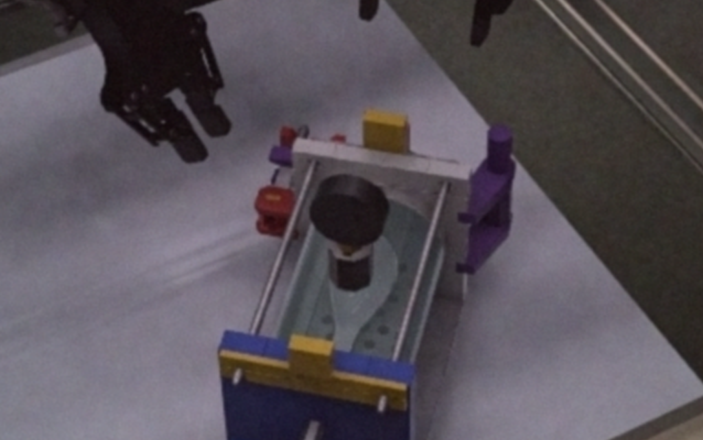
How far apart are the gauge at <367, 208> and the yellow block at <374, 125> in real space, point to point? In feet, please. approx. 0.3 ft
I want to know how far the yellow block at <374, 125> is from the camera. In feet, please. approx. 3.8 ft
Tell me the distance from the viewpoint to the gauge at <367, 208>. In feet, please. approx. 3.6 ft
